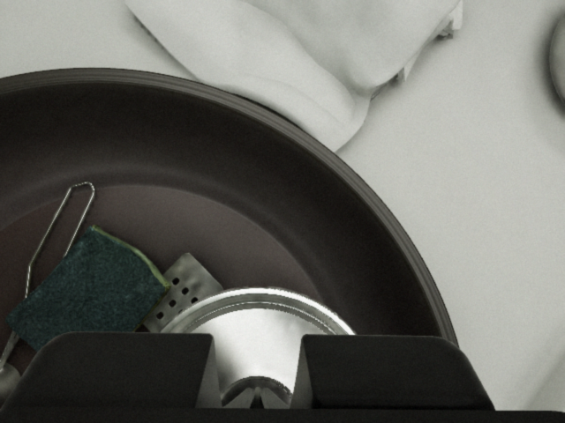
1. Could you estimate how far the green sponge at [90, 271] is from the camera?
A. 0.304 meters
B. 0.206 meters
B.
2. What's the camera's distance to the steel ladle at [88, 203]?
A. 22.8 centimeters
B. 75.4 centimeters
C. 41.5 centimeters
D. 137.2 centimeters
A.
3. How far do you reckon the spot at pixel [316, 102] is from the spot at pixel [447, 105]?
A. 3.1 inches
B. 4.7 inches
A.
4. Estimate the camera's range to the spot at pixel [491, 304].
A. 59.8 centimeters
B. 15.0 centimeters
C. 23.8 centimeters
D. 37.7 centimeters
C.
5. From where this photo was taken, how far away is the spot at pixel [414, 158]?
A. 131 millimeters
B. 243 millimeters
B.
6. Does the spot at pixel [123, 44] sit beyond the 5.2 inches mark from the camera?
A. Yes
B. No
A.
